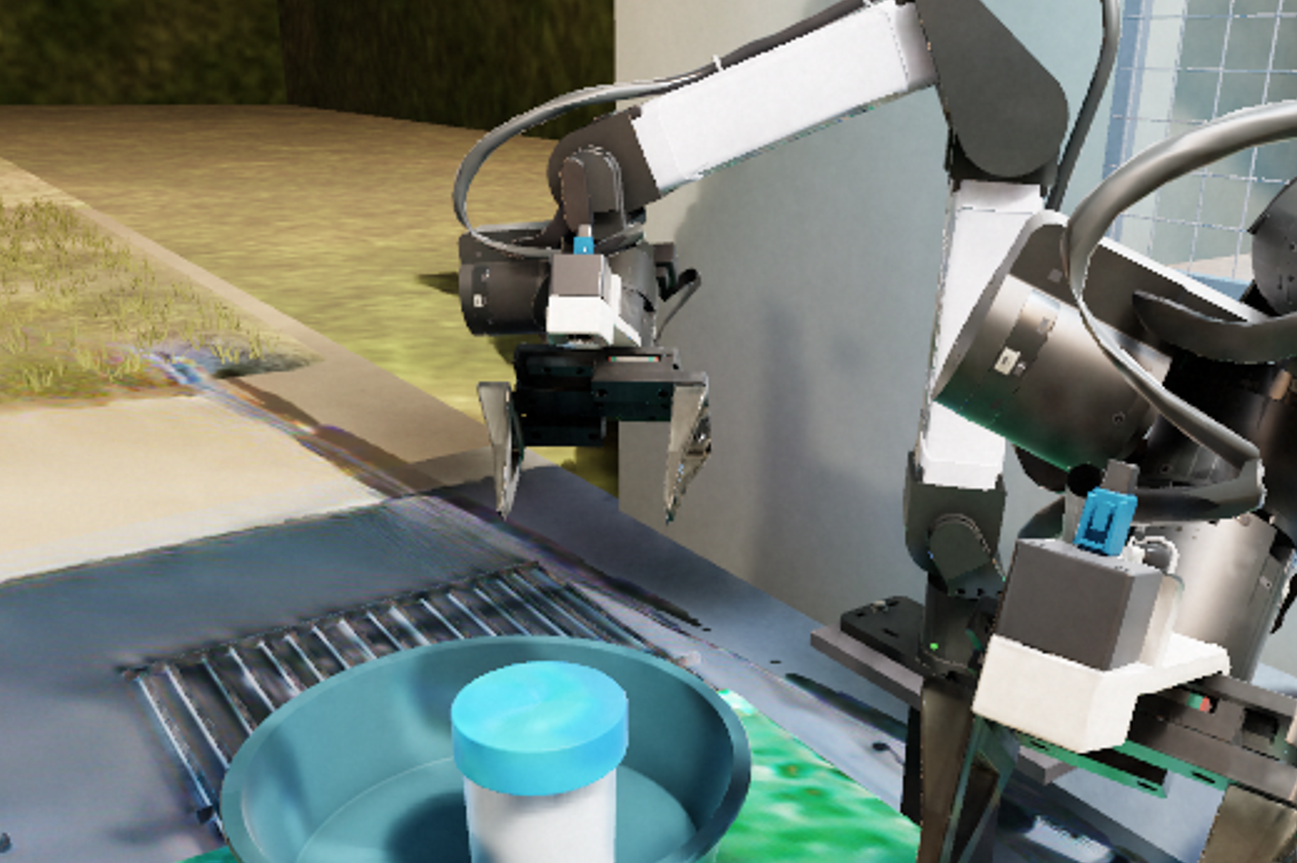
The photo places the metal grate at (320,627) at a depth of 215 centimetres.
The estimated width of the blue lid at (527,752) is 8 centimetres.
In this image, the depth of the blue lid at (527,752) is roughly 54 centimetres.
